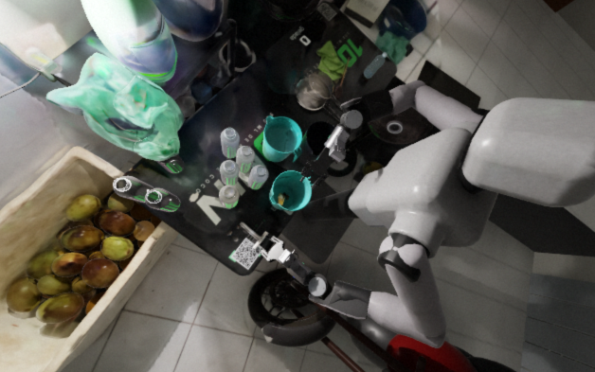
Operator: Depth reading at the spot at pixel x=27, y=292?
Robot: about 1004 mm
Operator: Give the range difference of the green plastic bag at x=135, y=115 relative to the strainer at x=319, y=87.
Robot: about -427 mm
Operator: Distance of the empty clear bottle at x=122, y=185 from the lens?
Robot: about 689 mm
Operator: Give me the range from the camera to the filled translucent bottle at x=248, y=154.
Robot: about 739 mm
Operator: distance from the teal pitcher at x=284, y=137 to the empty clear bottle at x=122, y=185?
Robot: about 588 mm
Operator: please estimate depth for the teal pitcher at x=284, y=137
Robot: about 877 mm
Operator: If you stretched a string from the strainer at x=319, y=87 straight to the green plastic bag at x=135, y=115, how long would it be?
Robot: about 770 mm
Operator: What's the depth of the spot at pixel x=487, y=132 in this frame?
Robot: about 315 mm
